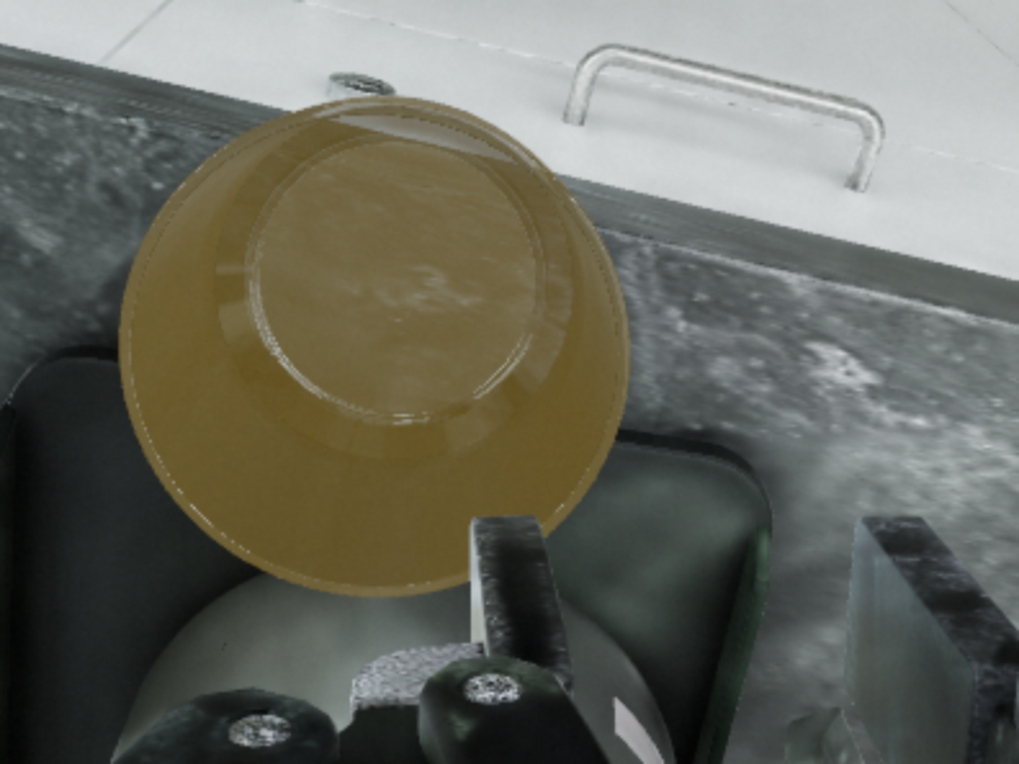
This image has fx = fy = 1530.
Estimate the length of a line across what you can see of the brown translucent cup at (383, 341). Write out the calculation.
Real size: about 11.0 cm
Opposite edges: (157, 474), (591, 219)
Size in the image = sqrt((591 - 157)^2 + (474 - 219)^2) = 503 px
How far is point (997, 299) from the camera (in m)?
0.42
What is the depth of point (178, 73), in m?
0.47
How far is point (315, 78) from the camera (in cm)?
50.2
